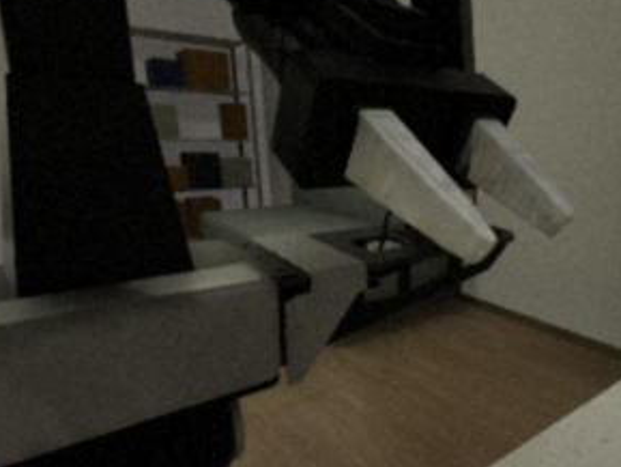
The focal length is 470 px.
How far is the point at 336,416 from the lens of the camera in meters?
1.736

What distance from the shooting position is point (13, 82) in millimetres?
383

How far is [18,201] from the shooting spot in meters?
0.378

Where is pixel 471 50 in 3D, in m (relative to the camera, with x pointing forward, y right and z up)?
(0.465, 0.172, 0.190)

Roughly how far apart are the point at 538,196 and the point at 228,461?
36.3 centimetres

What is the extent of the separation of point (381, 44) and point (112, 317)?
9.65 inches

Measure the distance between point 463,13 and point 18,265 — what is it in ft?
1.307

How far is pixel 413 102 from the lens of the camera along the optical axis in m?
0.187

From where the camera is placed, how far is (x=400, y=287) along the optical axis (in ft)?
1.551

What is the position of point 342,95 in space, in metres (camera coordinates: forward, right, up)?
(0.173, 0.015, 0.049)

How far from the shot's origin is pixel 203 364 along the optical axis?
0.370 m

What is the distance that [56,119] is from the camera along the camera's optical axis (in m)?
0.390

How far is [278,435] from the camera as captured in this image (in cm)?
168.1

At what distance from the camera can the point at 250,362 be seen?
1.261 feet

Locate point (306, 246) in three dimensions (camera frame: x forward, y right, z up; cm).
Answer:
(47.9, 0.6, -1.3)
